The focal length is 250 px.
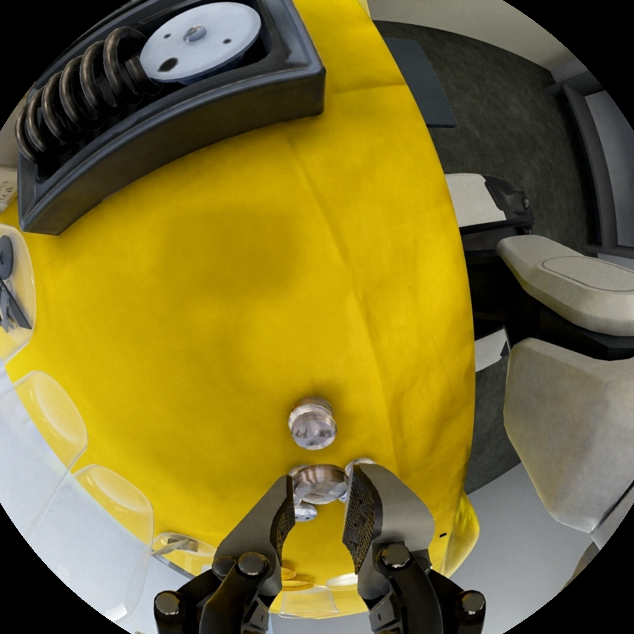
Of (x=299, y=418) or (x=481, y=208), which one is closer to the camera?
(x=299, y=418)

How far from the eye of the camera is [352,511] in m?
0.076

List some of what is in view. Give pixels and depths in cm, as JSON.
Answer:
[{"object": "clear tub", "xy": [319, 594], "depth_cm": 23.6}, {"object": "silvery disc", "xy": [321, 486], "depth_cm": 9.1}, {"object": "dark coil spring", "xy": [137, 93], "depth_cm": 7.4}]

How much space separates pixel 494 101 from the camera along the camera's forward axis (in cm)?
73.1

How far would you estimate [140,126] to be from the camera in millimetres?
67

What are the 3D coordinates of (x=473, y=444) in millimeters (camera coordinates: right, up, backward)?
(1014, -826, -1271)

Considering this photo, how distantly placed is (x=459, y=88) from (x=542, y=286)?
1.251 m

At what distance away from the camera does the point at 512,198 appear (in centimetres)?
51.0

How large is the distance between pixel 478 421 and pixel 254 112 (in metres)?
1.662

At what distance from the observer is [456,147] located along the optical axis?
31.66 inches

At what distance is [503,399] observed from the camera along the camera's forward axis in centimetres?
119.3

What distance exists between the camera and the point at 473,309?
1.904ft

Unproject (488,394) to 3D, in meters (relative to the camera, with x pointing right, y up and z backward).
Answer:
(0.976, -0.441, -1.162)

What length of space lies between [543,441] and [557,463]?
0.028 m

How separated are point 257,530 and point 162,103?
17.8cm

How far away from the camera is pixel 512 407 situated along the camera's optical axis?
0.200 m

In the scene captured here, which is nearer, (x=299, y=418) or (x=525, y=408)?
(x=299, y=418)

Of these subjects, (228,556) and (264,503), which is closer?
(228,556)
